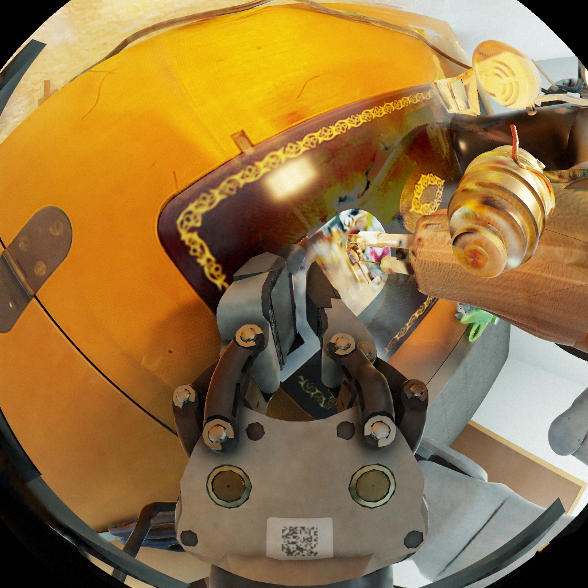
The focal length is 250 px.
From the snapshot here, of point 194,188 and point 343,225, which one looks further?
point 343,225

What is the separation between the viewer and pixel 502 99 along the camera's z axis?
11.3 cm

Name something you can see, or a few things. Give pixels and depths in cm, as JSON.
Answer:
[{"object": "thin curved cord", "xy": [237, 11], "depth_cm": 7.2}, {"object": "sewing machine needle bar", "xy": [398, 265], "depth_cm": 11.9}, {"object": "sewing machine presser bar", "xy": [375, 241], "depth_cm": 12.2}]

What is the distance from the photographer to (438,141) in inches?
6.96

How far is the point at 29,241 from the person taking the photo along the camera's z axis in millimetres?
75

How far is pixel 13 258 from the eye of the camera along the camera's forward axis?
71mm

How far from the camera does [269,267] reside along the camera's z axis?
93 millimetres

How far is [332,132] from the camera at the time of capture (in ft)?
0.44

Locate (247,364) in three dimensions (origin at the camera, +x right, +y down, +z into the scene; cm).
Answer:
(-1.5, 2.2, 7.6)

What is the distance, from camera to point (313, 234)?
14.1 cm

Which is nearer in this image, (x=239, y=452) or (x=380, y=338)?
(x=239, y=452)

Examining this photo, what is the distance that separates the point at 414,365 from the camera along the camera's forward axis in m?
0.22

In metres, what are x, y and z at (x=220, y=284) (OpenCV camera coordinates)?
(-0.037, -0.005, 0.124)

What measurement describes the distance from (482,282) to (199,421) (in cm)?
10.8

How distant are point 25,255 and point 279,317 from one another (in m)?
0.13

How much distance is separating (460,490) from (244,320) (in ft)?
1.49

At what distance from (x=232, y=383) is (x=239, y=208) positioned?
8.6 centimetres

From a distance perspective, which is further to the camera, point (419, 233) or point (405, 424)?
point (419, 233)
